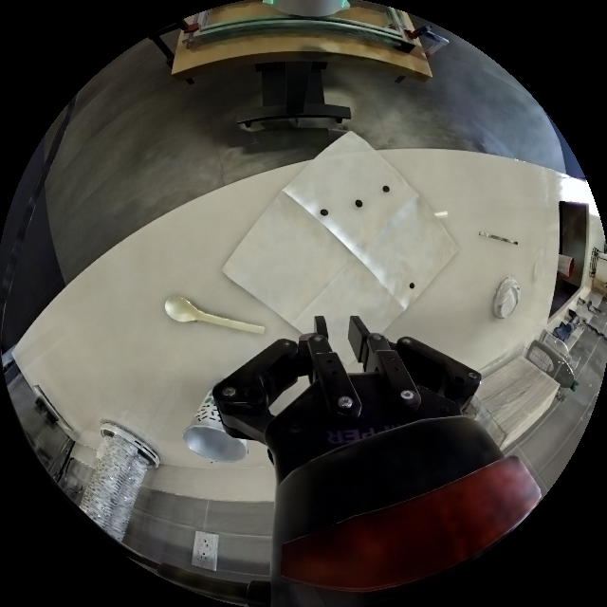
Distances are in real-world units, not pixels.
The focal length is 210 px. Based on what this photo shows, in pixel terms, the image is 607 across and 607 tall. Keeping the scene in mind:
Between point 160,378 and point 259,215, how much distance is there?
1.085ft

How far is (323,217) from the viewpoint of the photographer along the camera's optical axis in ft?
0.78

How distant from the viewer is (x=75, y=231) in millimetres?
861

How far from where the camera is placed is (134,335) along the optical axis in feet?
0.91

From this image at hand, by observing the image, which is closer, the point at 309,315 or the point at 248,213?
the point at 248,213

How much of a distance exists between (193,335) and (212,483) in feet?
1.54

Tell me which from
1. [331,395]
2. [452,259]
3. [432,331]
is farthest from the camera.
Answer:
[432,331]

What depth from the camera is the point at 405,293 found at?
0.28 m

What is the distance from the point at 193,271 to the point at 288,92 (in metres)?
0.83

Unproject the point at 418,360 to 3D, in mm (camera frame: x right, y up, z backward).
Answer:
(72, -36, -117)

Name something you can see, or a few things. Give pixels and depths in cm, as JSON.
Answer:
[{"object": "spoon", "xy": [187, 311], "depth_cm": 26.7}, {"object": "white paper towel", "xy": [358, 265], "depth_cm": 25.7}]

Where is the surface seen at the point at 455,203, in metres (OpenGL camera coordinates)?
(0.227, 0.149, -0.236)

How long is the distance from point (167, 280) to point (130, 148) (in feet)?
4.48

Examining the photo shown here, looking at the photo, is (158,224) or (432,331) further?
(432,331)

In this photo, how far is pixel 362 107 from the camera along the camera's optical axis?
79.7 centimetres

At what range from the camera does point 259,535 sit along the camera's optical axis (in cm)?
26.6

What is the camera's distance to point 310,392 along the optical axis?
0.277 feet

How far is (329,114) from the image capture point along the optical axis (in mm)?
730
